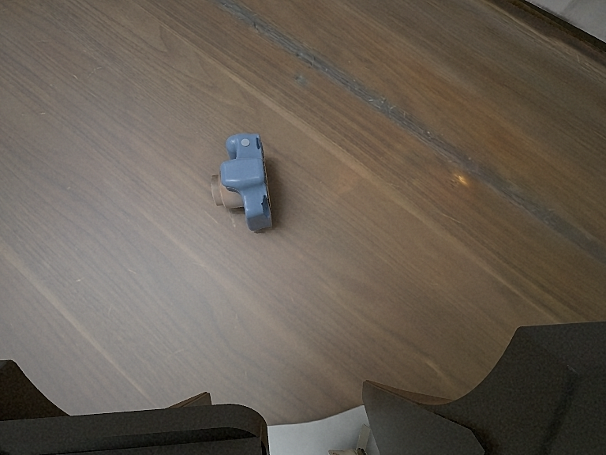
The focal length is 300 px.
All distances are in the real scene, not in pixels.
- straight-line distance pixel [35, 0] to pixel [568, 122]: 64.6 centimeters.
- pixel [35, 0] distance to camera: 35.3 centimeters.
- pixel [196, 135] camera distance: 31.6 centimeters.
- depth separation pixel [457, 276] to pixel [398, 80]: 6.1 centimeters.
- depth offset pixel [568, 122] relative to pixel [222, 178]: 10.7 centimeters.
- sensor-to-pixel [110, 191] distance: 29.3 centimeters.
